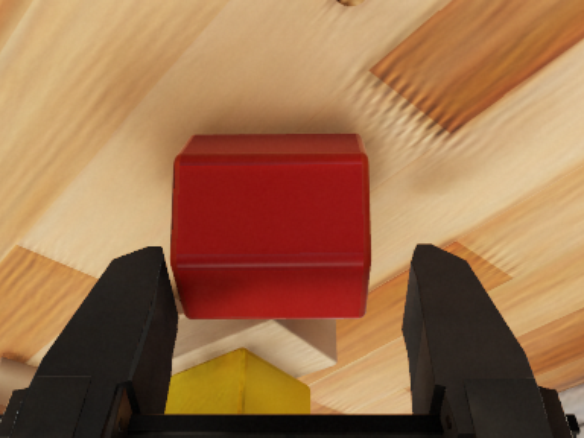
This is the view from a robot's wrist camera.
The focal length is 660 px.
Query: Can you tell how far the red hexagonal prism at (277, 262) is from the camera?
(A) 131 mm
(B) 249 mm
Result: A
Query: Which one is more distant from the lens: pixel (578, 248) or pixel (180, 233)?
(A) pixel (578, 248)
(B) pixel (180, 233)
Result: A
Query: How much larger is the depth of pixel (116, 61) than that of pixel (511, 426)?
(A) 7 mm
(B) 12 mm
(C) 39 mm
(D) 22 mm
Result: C
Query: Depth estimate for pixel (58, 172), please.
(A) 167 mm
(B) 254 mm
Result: A
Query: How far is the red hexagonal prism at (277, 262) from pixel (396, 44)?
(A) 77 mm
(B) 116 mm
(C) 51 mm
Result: C
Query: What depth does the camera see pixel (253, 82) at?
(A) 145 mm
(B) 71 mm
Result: A
